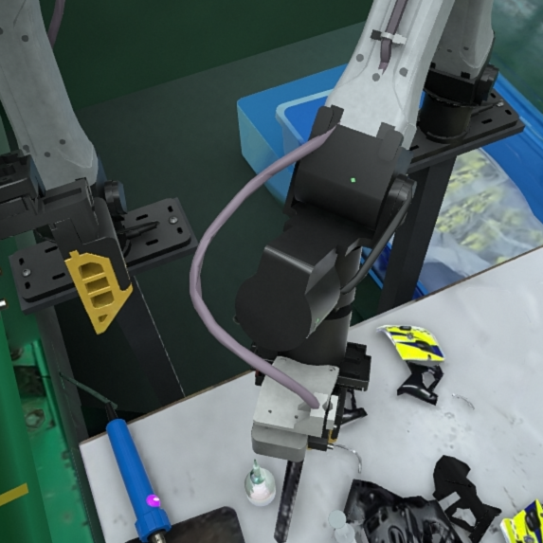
[INFO] camera depth of the white squeeze bottle near <265, 487>: 560 mm
[INFO] d_depth(the curved panel near <409, 348>, the soldering iron near <151, 527>): 102 mm
[INFO] point <323, 152>-point <305, 59> closer to camera: Point <323, 152>
[INFO] camera-to-point <339, 244> distance: 436 mm
